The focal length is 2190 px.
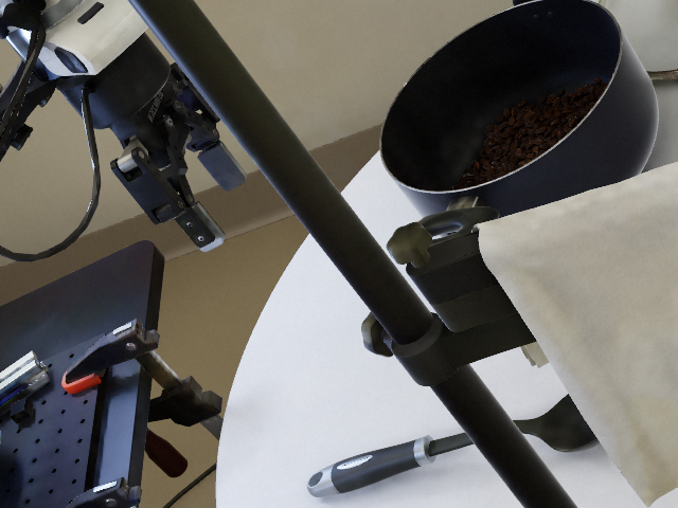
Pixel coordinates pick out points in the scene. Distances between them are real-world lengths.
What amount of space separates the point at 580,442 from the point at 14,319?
2.356 ft

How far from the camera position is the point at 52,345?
2.146 meters

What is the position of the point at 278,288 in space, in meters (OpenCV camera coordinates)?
(-0.059, 0.033, 2.107)

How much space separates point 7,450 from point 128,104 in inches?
22.78

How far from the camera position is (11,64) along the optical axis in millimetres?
3418

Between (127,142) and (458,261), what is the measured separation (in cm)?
42.2

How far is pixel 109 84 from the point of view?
1.555 metres

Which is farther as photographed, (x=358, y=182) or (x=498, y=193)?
(x=358, y=182)

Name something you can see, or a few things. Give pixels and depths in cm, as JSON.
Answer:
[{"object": "coffee beans", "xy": [522, 125], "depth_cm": 206.0}, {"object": "black spoon", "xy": [345, 477], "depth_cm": 182.5}]

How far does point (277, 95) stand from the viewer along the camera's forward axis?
11.150 ft

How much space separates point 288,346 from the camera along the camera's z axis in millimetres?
2033

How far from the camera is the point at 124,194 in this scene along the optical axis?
3583 mm

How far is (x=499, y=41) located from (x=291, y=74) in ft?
4.384

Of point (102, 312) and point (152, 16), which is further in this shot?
point (102, 312)

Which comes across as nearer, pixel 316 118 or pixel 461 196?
pixel 461 196

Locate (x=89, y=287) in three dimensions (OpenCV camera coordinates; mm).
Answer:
(-249, 33, 2184)

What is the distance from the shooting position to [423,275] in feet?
4.065

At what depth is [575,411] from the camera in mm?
1751
